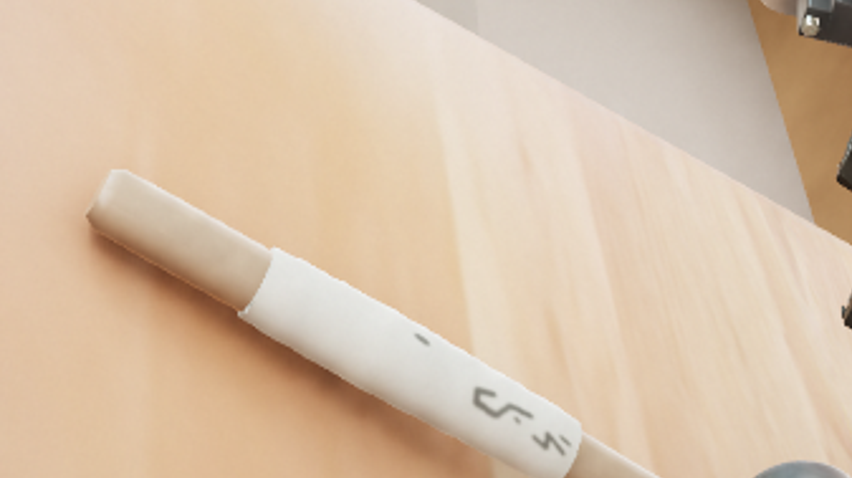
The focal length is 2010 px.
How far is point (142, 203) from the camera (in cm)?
60.0
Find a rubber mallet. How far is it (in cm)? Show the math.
Location: (175, 231)
Edge pixels: (369, 392), (409, 321)
Span in the image = sqrt((409 - 369)**2 + (392 - 321)**2) = 81 px
Actual span ~ 2.5 cm
Depth = focal length * actual span / span in the image = 2010 * 2.5 / 81 = 62.0 cm
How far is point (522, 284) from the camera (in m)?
0.745
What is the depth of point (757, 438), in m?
0.774
